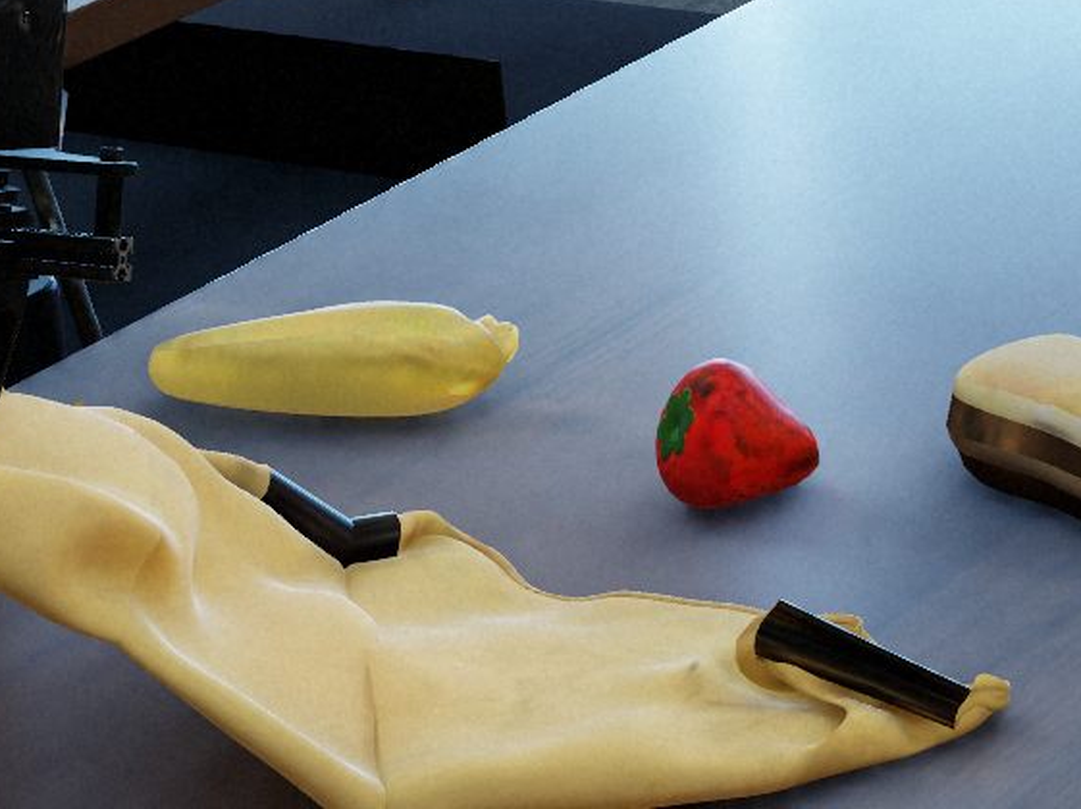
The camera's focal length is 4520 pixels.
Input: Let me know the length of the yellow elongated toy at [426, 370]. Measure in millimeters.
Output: 107 mm
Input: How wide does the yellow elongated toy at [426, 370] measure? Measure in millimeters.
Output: 31 mm
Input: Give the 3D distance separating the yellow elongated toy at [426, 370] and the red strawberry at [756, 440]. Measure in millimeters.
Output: 123 mm
